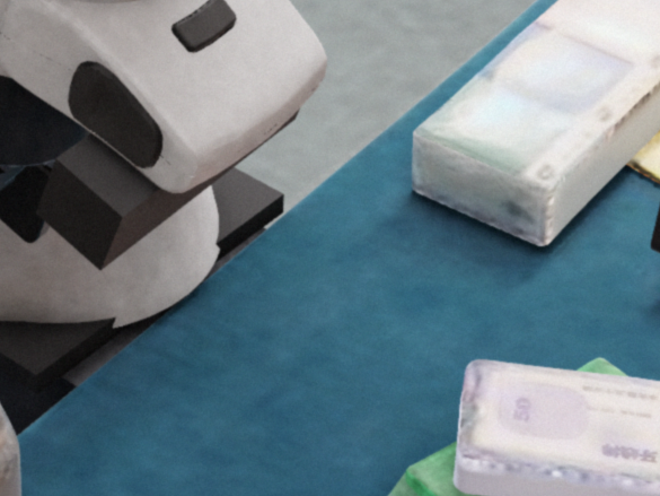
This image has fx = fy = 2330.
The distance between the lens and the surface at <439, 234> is 1123 millimeters.
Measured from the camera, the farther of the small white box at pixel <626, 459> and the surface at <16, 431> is the surface at <16, 431>.
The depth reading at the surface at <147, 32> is 623 millimeters.
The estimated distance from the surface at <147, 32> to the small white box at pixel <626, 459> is 371 millimeters.
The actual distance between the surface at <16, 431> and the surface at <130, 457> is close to 108 millimeters.
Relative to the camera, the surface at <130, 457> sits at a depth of 1000 millimeters.
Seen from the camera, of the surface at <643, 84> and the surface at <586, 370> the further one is the surface at <643, 84>.
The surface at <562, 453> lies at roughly 924 millimeters from the camera.
